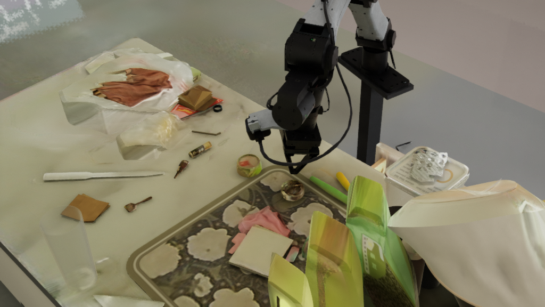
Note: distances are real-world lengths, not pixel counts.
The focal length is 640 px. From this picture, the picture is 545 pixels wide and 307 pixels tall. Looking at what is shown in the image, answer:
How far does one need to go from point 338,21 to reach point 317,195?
34.4cm

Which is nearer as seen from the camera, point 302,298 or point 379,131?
point 302,298

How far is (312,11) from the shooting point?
3.615ft

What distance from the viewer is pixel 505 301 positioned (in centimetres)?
84.9

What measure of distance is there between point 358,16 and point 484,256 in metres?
0.657

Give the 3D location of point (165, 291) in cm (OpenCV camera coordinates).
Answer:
(-18.4, 23.7, 108.9)

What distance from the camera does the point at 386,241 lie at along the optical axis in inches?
35.81

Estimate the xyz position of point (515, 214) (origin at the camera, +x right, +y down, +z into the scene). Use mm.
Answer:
(338, 85, 882)

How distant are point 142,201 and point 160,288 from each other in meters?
0.225

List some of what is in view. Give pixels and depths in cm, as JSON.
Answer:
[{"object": "off-white square slab", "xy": [258, 255], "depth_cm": 112.7}, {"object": "plastic bag", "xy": [72, 96], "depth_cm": 145.3}, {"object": "clear bag", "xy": [134, 143], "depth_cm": 134.2}, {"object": "clear cup", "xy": [74, 254], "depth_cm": 103.5}]

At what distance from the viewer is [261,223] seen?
1.194 m

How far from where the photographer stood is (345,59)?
1.624 meters

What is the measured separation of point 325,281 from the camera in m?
0.932

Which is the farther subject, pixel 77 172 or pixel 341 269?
pixel 77 172

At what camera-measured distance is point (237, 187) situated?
1.283 metres

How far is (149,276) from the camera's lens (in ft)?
3.663

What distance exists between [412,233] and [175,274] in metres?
0.446

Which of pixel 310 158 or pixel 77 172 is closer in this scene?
pixel 310 158
